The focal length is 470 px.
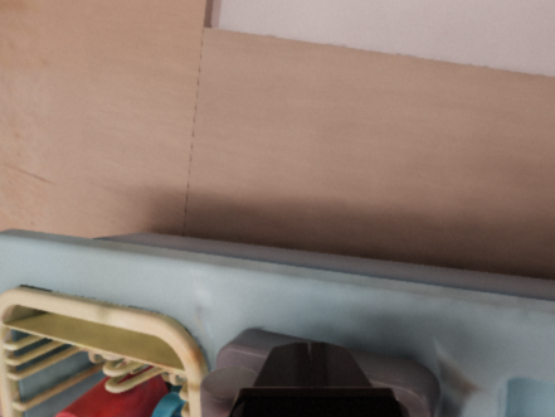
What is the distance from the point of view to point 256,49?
288 mm

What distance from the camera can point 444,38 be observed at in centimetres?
24.3

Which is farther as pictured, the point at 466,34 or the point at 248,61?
the point at 248,61

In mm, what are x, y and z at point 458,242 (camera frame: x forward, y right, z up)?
(252, 100, -19)

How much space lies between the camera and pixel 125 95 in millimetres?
344

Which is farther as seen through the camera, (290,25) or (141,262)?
(290,25)

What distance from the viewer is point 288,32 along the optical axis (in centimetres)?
28.4

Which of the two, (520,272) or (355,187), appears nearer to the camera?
(520,272)

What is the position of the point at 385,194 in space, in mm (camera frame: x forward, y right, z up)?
(266, 63, 8)

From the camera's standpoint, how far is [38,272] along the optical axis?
247 mm

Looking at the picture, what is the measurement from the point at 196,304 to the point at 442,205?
142 mm

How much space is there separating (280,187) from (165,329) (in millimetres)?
126

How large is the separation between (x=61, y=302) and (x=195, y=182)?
125mm

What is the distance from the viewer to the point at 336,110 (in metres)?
0.271

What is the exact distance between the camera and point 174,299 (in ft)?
0.677

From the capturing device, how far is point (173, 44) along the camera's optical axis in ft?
1.039

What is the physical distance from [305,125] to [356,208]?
0.059 metres
